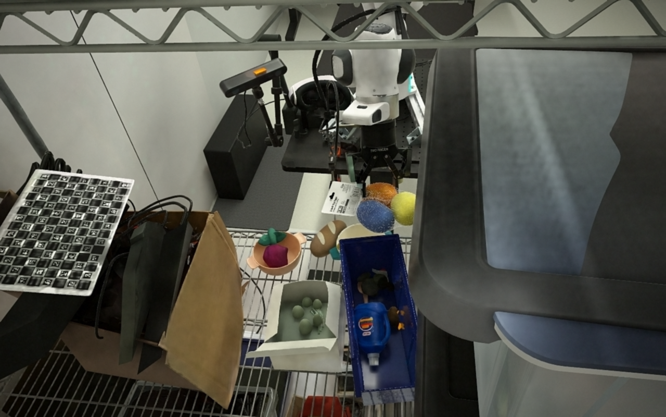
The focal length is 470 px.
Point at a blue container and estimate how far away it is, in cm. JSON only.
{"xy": [374, 335], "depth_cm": 95.9}
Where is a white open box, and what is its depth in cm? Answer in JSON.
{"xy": [314, 325], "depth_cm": 95.7}
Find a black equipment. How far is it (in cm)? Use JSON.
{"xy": [171, 264], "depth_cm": 87.4}
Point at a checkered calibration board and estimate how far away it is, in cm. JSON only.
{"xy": [45, 227], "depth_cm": 88.8}
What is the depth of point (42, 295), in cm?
83.0
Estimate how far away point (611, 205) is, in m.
0.465
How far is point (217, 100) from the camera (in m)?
2.494
